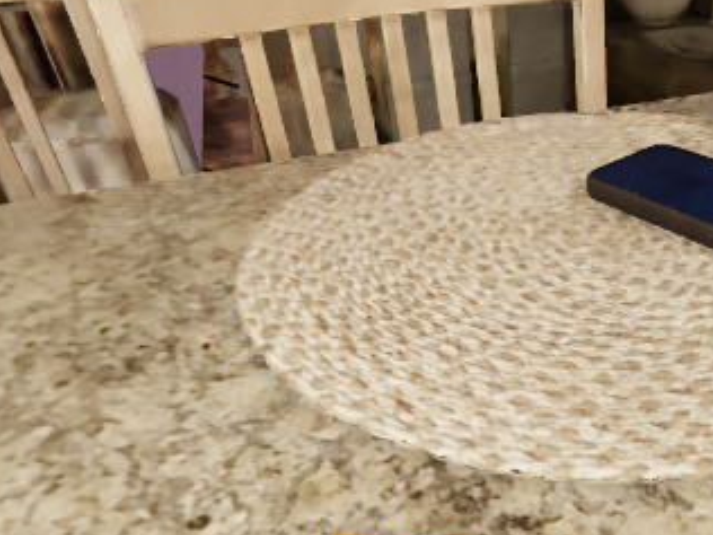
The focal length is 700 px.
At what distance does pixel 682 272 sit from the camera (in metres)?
0.32

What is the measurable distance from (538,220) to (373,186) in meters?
0.12

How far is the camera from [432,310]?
0.33 metres

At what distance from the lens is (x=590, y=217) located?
38.2 centimetres

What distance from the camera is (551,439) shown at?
23.9cm

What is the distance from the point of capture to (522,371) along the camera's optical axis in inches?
10.85

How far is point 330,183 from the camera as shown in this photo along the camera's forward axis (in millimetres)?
475

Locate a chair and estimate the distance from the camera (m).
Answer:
[229,10], 0.716 m

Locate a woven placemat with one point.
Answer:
(524, 364)

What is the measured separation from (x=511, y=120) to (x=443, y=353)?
11.46 inches

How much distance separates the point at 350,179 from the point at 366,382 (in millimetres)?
215

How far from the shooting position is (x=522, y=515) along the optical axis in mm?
218

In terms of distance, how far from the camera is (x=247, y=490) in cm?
25.5

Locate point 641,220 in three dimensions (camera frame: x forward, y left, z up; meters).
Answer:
(0.370, -0.159, 0.028)

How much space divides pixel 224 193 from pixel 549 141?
0.722ft

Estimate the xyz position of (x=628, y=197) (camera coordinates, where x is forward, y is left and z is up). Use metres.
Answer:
(0.372, -0.151, 0.040)
